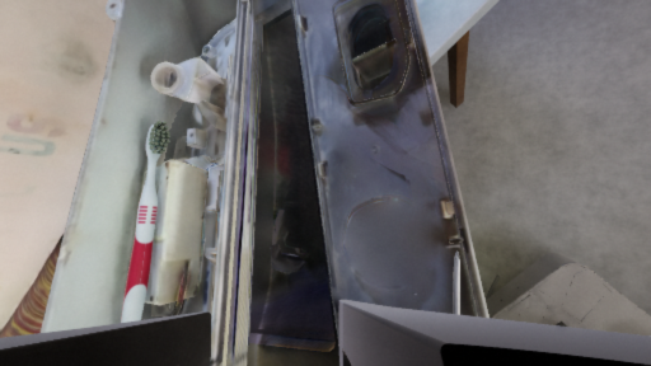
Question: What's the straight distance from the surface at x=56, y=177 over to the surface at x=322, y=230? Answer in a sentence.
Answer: The real-world distance between the surface at x=56, y=177 and the surface at x=322, y=230 is approximately 1.598 m.

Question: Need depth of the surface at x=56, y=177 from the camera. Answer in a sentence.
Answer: From the lens, the surface at x=56, y=177 is about 1.188 m away.

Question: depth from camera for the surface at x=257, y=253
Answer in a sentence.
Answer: Looking through the camera, the surface at x=257, y=253 is about 0.484 m away.

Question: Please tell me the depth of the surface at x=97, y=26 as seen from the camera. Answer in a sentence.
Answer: The surface at x=97, y=26 has a depth from the camera of 0.862 m.

